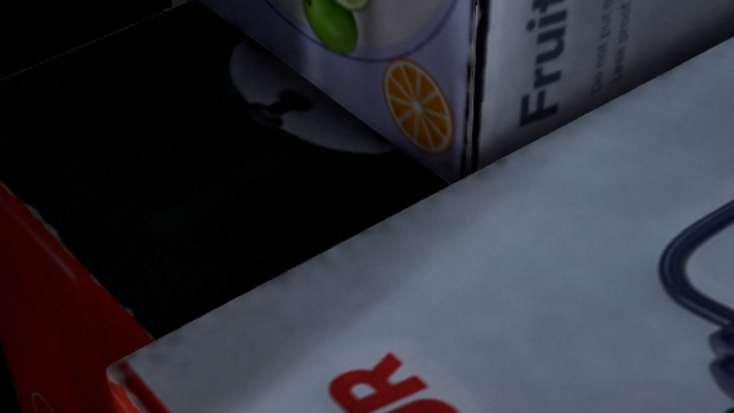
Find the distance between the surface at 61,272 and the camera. 28.0 centimetres
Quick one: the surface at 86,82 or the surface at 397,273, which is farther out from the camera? The surface at 86,82
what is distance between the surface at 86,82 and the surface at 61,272 5.1 centimetres
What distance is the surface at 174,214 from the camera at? 27.6 centimetres
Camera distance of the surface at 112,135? 29.7 centimetres
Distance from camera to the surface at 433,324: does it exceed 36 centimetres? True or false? False
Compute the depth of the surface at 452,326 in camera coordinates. 22.3 centimetres
